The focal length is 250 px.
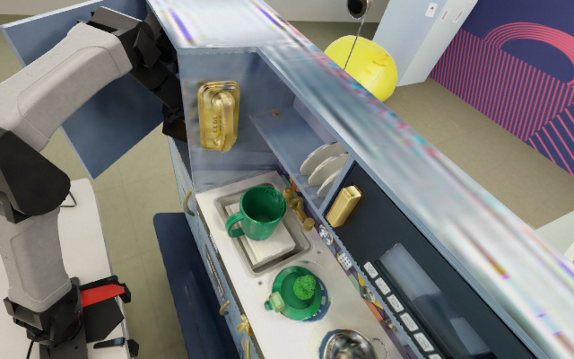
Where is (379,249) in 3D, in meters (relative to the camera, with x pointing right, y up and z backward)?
(0.110, -0.083, -0.296)

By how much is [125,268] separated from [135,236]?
0.598 ft

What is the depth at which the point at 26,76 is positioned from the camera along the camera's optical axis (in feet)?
0.957

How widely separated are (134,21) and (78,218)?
1.841 feet

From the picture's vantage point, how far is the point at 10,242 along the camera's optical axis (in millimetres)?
334

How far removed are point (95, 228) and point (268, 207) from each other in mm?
472

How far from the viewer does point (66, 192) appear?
1.136 ft

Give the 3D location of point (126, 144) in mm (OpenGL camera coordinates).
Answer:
(-384, 84, -597)

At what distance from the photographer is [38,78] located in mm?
293

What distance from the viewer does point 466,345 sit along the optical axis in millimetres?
244

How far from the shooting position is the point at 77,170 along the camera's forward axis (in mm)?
1598

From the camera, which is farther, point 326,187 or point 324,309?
point 324,309

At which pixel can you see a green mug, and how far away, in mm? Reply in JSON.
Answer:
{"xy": [265, 204], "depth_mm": 590}

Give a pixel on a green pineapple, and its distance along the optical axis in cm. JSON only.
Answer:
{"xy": [305, 282], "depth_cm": 46.1}

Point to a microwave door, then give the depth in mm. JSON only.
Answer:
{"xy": [415, 277], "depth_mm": 274}

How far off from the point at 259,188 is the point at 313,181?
0.174 meters

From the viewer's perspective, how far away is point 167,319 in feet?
3.920

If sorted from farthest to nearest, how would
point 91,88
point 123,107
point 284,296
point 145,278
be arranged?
1. point 145,278
2. point 123,107
3. point 284,296
4. point 91,88

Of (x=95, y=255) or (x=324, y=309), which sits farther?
(x=95, y=255)

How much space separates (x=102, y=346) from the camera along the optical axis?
1.637 feet
